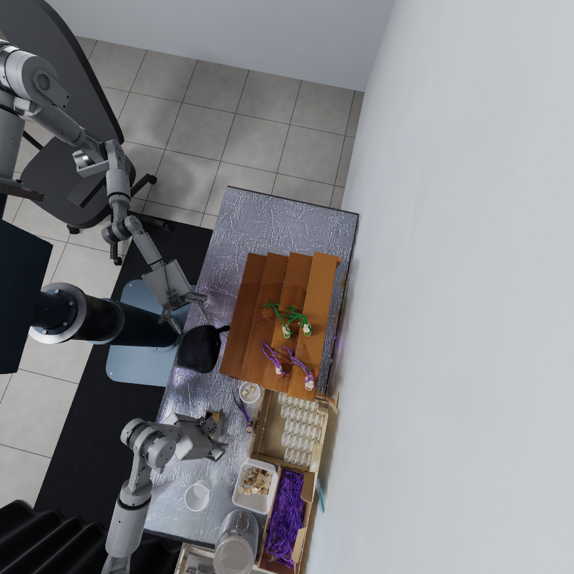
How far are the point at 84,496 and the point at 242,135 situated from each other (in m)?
2.38

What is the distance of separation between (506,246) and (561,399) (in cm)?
15.2

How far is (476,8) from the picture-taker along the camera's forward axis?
512mm

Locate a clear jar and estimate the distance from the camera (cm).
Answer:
(238, 565), 76.4 cm

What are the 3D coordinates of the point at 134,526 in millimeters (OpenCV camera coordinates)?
(-263, 411, 498)

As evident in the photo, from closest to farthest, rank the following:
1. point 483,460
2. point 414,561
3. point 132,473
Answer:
point 483,460 < point 414,561 < point 132,473

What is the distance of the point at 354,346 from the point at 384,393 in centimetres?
27.7

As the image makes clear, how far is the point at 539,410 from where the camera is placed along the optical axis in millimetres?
225

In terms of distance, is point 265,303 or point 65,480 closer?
point 265,303

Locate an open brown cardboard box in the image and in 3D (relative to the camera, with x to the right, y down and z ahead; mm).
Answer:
[267,561], at (-59, 811, 870)

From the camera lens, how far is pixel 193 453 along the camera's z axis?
2.086 ft

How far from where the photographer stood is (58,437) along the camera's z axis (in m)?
1.60

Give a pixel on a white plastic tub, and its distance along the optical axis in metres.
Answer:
(252, 501), 0.880 metres

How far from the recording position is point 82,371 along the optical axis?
1685 millimetres

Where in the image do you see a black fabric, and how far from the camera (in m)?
[195, 357], 0.991 m

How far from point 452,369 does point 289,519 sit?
847 mm

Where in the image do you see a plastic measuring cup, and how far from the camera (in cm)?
[199, 489], 92.2 cm

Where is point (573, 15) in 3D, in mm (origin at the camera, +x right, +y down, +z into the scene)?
(267, -254, 284)

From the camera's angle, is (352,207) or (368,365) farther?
(352,207)

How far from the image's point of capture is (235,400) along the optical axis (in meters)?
0.98

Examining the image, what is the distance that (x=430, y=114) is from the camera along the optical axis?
619 millimetres

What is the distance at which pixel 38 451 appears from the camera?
1586 mm
